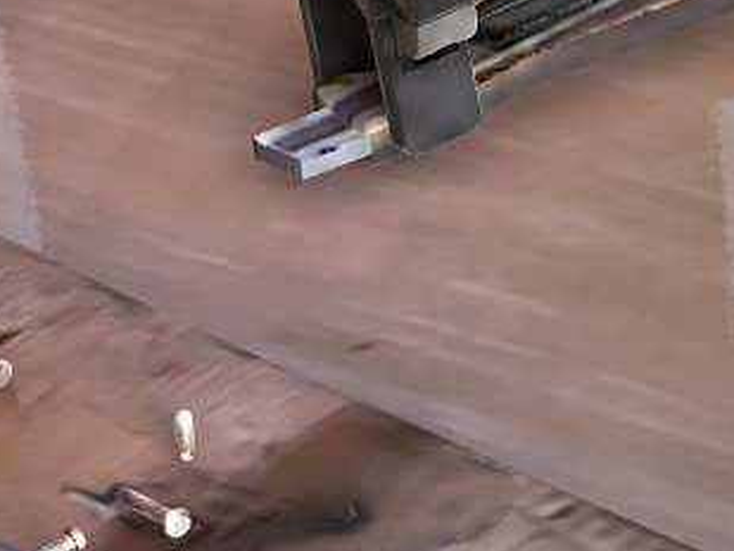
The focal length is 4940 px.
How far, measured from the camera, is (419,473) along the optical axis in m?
1.05

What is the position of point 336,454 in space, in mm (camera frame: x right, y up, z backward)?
(-7, -38, -1056)

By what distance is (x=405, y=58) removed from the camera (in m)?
1.15

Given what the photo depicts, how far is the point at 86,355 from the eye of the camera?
1.10m

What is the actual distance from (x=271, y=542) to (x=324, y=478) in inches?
0.94

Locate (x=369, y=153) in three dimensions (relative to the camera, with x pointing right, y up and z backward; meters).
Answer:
(0.001, 0.029, -1.163)

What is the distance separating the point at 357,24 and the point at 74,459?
0.534 feet

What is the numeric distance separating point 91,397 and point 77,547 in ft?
0.20

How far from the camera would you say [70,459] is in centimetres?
106.8

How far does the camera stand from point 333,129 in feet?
3.82

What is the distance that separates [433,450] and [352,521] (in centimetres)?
2.9

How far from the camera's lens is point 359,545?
1.03 metres

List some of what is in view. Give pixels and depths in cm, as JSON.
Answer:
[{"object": "yellow black utility knife", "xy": [621, 15], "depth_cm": 118.3}]

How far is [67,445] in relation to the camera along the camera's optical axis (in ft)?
3.52

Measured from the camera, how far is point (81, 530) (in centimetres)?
104.5
